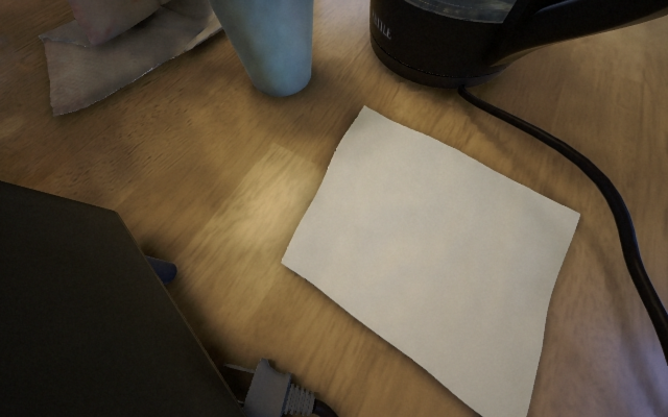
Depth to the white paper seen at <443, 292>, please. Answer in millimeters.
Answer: around 123 mm
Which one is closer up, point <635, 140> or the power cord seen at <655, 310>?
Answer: the power cord seen at <655, 310>
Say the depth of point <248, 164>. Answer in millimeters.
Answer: around 162 mm
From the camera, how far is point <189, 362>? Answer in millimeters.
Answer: around 85 mm
